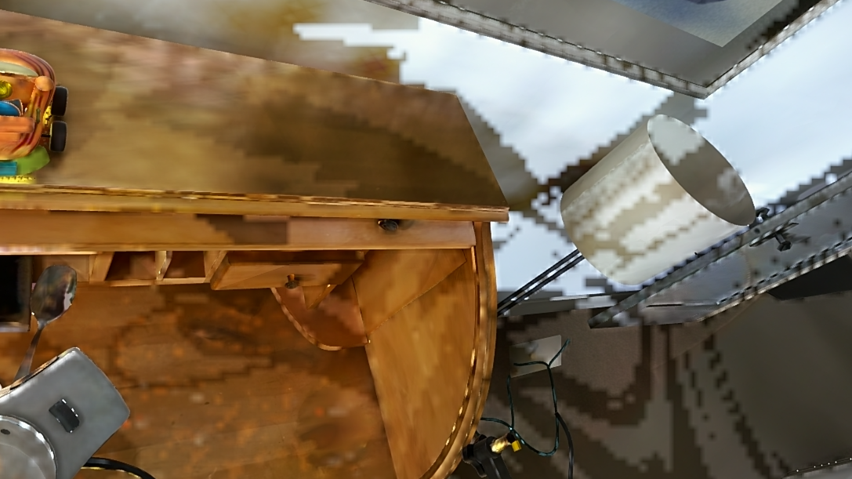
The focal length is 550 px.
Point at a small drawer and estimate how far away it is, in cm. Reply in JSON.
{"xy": [275, 270], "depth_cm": 78.4}
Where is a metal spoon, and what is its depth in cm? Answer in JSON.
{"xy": [47, 298], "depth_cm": 60.1}
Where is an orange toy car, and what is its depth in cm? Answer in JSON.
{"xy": [2, 85], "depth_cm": 46.2}
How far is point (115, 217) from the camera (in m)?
0.545
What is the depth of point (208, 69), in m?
0.666
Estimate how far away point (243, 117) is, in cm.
64.7
